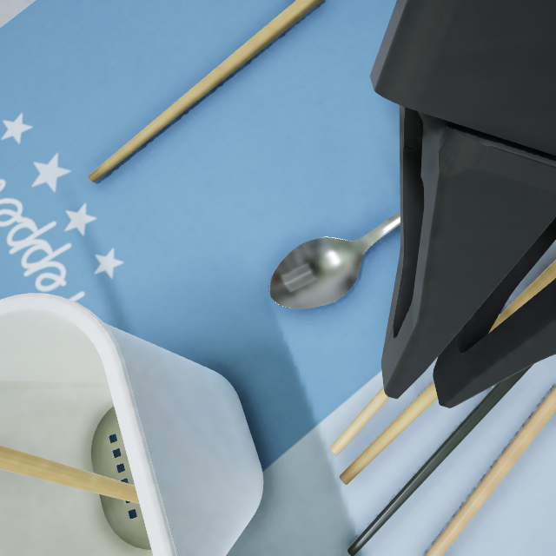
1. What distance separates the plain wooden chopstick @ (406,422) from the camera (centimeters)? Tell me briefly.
It's 19.9 centimetres away.
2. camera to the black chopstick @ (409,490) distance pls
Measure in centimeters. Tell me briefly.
Somewhere near 19.5 centimetres.
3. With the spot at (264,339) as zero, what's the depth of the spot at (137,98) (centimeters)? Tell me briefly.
About 3.4 centimetres further away.
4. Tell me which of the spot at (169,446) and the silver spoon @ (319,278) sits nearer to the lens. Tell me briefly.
Looks like the spot at (169,446).
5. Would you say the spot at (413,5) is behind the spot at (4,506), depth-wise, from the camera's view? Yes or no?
No.
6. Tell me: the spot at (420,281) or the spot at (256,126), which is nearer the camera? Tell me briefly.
The spot at (420,281) is closest.
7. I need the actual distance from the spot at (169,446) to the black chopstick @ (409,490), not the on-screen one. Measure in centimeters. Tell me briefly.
Just about 11.6 centimetres.
